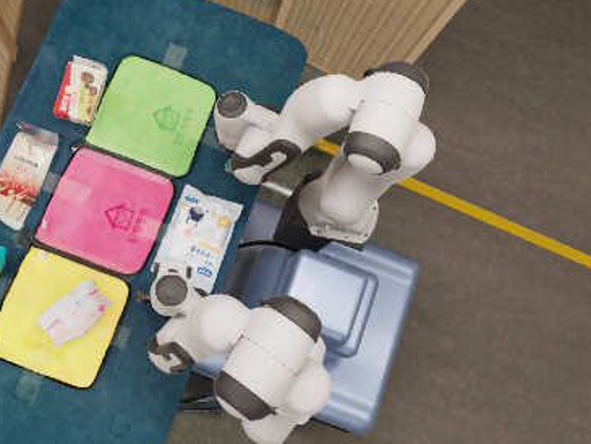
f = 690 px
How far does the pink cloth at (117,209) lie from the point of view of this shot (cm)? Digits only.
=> 179
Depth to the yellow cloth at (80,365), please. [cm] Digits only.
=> 170
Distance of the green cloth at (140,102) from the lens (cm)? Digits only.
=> 186
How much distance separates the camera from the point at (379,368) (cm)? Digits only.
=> 221
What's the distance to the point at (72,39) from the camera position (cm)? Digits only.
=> 187
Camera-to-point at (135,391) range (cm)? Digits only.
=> 172
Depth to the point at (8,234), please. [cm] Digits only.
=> 173
